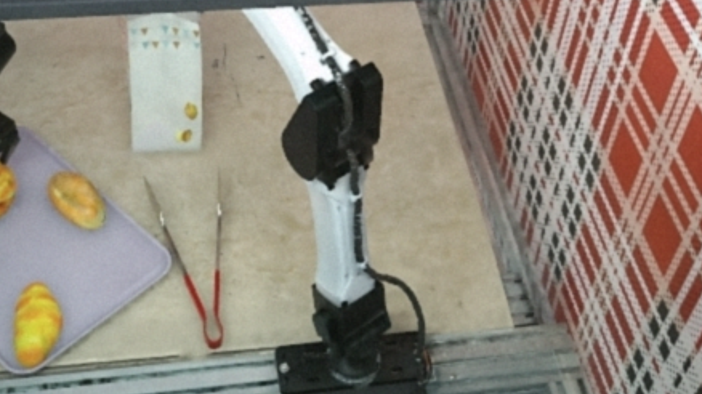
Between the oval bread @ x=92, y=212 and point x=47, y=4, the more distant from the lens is the oval bread @ x=92, y=212.
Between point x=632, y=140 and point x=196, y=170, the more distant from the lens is point x=196, y=170.
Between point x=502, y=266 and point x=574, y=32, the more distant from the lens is point x=502, y=266.
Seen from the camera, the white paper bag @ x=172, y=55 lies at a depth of 151 cm.
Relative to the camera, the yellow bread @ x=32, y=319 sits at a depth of 140 cm.
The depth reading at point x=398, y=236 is 158 cm.
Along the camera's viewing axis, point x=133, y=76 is 152 cm out.
